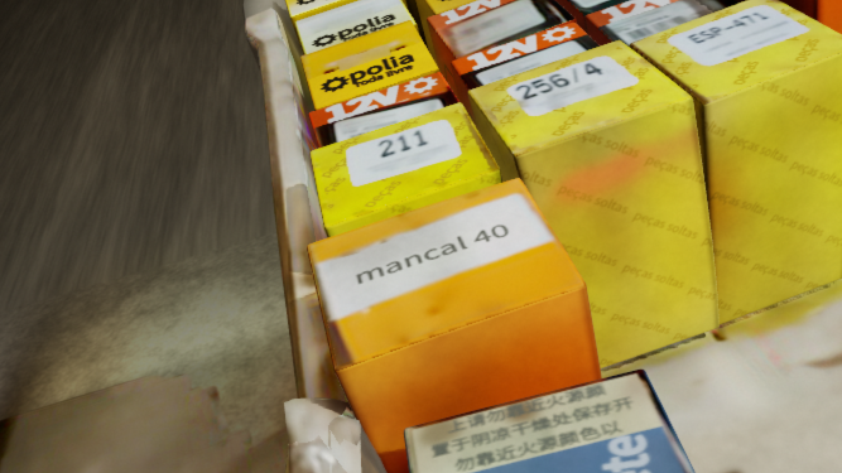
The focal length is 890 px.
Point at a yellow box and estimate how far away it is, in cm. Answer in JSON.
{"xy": [774, 158], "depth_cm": 29.3}
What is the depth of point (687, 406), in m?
0.31
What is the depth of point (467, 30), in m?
0.39
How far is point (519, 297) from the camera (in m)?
0.21
